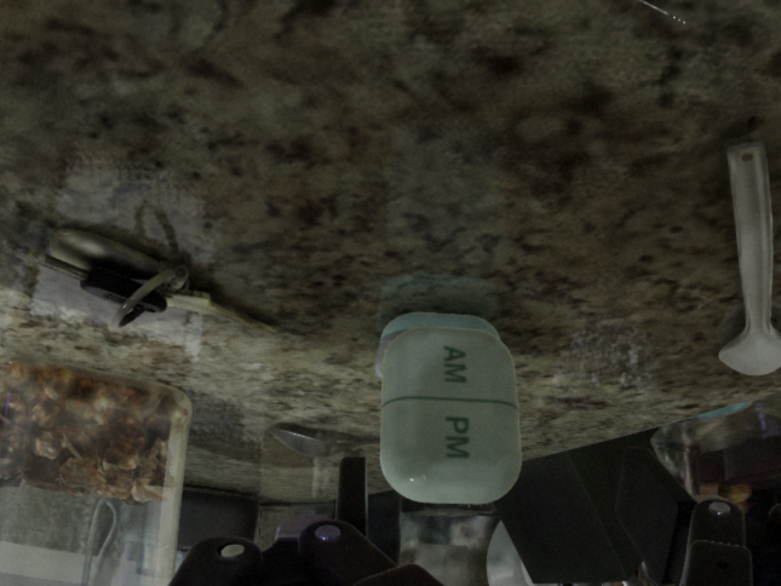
Relative to my fingers, the keys at <69, 254> is on my left.
To point right at the clear snack jar at <53, 509>, I need to shift 18.6 centimeters left and 6.6 centimeters down.
In this image, the surface at <564, 430> sits on the gripper's right.
